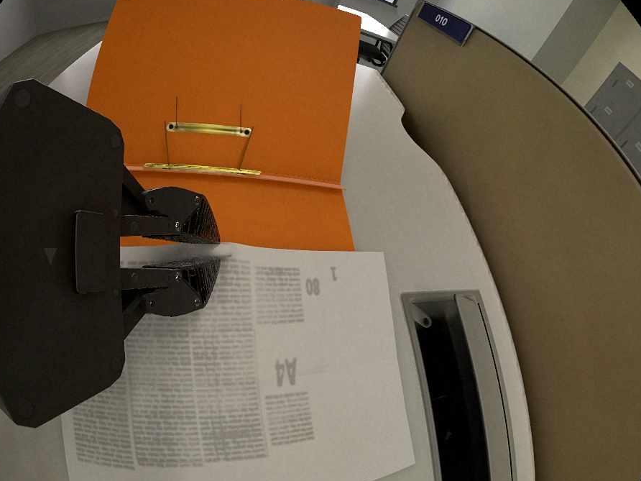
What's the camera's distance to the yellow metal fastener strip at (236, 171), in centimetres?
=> 28.5 cm
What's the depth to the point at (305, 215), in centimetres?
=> 29.8 cm
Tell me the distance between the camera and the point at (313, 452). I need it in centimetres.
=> 16.9 cm
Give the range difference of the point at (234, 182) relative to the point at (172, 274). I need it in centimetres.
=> 17.6 cm
